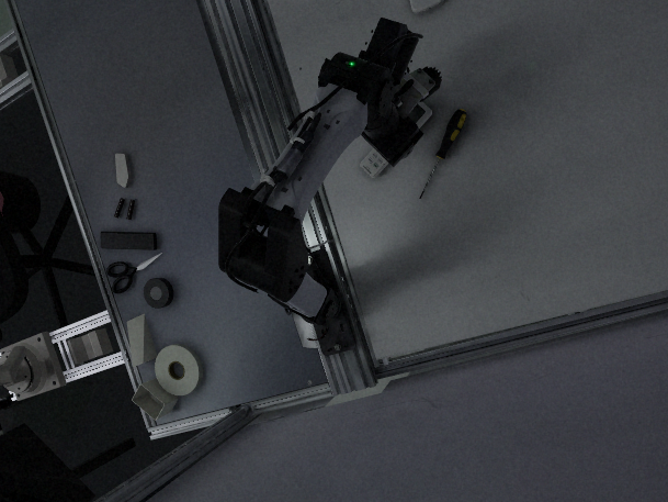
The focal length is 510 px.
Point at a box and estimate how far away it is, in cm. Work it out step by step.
Position in the image: (155, 400)
Edge pixels: (139, 385), (170, 411)
Size in pixels = √((170 − 139)² + (411 − 385)²) = 40 px
True size ≈ 8.9 cm
Depth = focal length × true size ÷ size in pixels = 510 × 8.9 ÷ 40 = 113.5 cm
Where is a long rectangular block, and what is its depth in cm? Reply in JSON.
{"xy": [146, 237], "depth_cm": 109.3}
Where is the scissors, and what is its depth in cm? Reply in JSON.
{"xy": [122, 277], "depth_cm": 113.5}
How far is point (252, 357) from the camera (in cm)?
106.0
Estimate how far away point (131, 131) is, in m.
1.087
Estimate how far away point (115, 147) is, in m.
1.106
